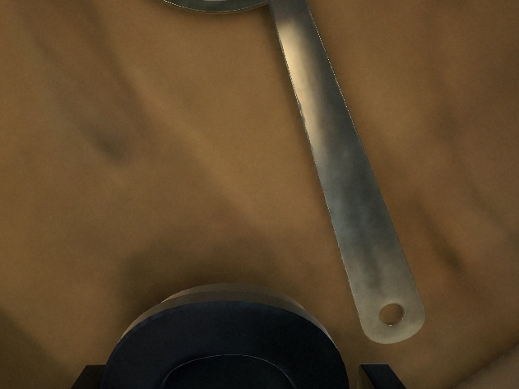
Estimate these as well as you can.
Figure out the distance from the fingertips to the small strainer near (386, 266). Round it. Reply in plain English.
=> Right now, the small strainer is 5 cm from the gripper tips.
